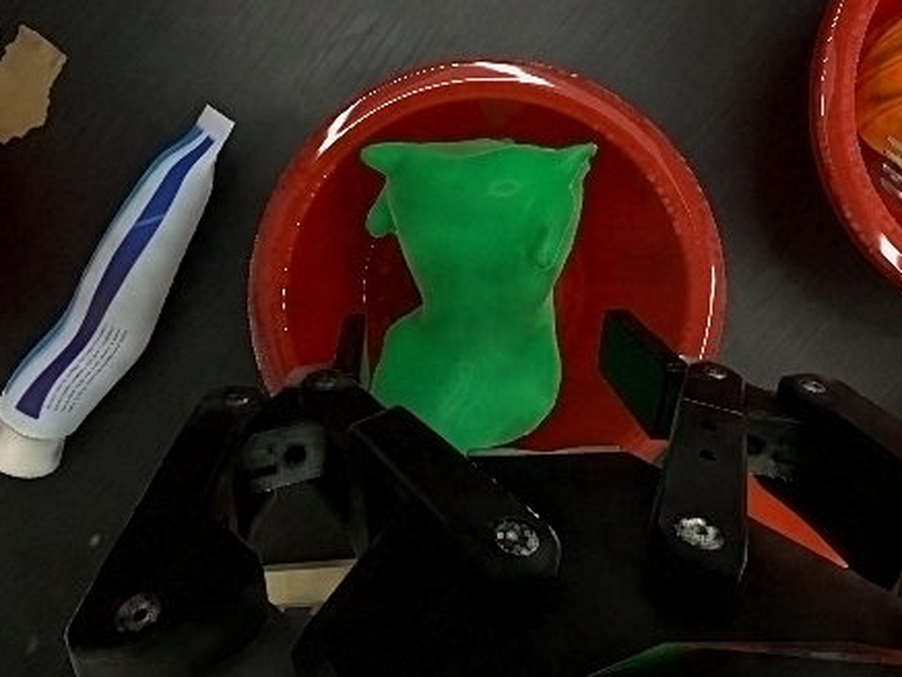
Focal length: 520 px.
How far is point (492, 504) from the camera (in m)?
0.08
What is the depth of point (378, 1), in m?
0.23
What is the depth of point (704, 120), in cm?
23.8
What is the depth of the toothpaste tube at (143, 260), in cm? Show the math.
Real size ≈ 15.4 cm
Endpoints: (29, 437), (233, 123)
Size in the image = sqrt((233 - 29)^2 + (437 - 123)^2) = 374 px
Distance = focal length * real size / size in the image = 520 * 15.4 / 374 = 21.4 cm
